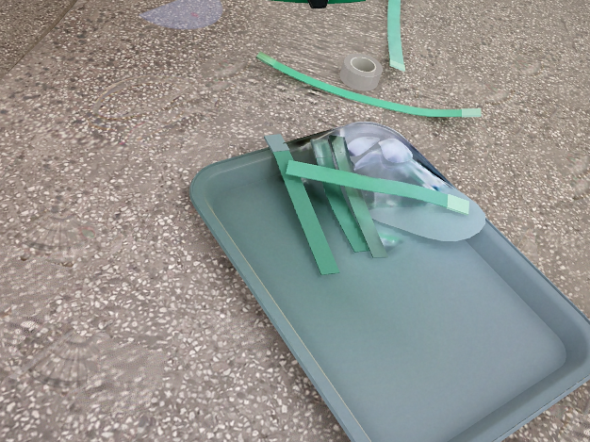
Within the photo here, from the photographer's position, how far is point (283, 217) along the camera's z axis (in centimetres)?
48.0

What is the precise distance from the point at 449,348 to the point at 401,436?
7.9 centimetres

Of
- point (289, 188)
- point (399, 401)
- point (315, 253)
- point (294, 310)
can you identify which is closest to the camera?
point (399, 401)

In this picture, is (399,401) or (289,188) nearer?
(399,401)

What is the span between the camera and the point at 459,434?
0.38 meters

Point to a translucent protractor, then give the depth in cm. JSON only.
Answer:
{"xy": [200, 10], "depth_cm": 66.5}

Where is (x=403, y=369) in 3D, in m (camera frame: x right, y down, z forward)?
(0.073, 0.099, 0.407)

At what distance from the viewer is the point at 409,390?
1.302 feet

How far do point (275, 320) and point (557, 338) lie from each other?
21.4cm

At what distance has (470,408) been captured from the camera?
39.6 cm

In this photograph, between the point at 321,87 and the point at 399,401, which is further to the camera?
the point at 321,87

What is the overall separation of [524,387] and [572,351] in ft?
0.17

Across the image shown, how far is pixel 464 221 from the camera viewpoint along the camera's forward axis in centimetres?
48.9

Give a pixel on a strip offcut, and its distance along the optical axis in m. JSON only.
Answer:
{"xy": [345, 214], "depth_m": 0.492}

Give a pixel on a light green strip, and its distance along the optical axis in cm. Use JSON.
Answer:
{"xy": [408, 108], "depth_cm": 61.1}

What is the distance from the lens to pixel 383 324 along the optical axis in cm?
42.8

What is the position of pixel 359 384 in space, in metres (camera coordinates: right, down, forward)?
(0.042, 0.106, 0.393)

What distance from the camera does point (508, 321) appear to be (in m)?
0.45

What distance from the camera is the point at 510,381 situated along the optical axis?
416mm

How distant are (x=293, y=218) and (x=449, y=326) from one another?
143 millimetres
